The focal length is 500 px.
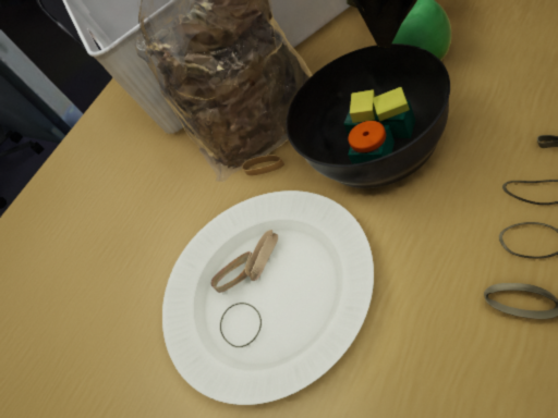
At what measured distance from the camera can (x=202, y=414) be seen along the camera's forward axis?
46.1 centimetres

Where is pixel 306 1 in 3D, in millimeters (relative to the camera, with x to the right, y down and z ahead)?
(39, -288, 693)

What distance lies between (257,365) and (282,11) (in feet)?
1.550

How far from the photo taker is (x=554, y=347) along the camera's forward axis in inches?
14.79

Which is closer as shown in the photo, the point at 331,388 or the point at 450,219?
the point at 331,388

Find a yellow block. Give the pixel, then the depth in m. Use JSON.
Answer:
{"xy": [381, 103], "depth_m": 0.520}

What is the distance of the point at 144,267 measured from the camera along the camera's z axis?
60.1 cm

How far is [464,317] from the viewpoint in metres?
0.415

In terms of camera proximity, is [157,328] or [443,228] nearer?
[443,228]

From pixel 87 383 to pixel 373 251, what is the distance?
33.4 centimetres

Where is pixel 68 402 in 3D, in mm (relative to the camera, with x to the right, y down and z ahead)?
(-224, 206, 531)

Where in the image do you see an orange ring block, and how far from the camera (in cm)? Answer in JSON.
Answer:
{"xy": [368, 140], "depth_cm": 50.8}

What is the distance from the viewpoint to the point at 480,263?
17.16 inches

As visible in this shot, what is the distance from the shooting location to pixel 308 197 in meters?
0.532

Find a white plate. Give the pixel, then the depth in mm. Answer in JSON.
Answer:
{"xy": [295, 307], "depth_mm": 483}

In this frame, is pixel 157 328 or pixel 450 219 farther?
pixel 157 328

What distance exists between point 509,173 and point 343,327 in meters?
0.216

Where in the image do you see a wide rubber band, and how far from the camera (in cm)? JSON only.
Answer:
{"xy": [488, 290], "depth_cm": 41.5}

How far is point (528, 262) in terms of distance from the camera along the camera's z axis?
1.377 ft

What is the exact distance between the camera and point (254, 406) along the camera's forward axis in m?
0.445

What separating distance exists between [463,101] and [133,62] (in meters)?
0.401
